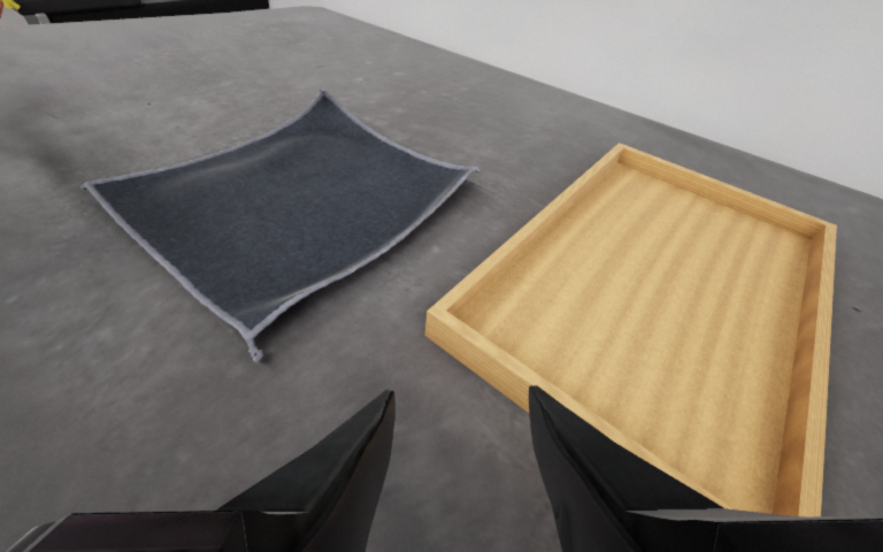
Query: how far forward must the claw go to be level with pixel column 212, row 470
Measure in centimetres.
Result: 4.0
Query: Please say whether the dark grey cloth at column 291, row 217 lies to the right of the robot's hand. Answer yes or no.
Result: No.
Query: The wooden tray wall at column 691, row 182 is the target. How far do I shift sideways and vertically to align? Measure in centimetres.
Result: right 23.8, up 6.1
Query: what sideways move puts the gripper in line with pixel column 643, row 244? Measure in centimetres.
Result: right 15.9
Query: Looking at the image, is pixel column 642, row 283 situated on the gripper's left or right?
Result: right
Query: What's the lateral misalignment of pixel column 212, row 470 relative to the jaws? Measure in centimetres.
Result: left 11.5
Query: how far ahead of the gripper tips is the dark grey cloth along its axis
Measure in centimetres.
Result: 19.2
Query: how far ahead of the gripper tips is the wooden tray wall at column 691, row 182 along its axis
Measure in centimetres.
Result: 29.1
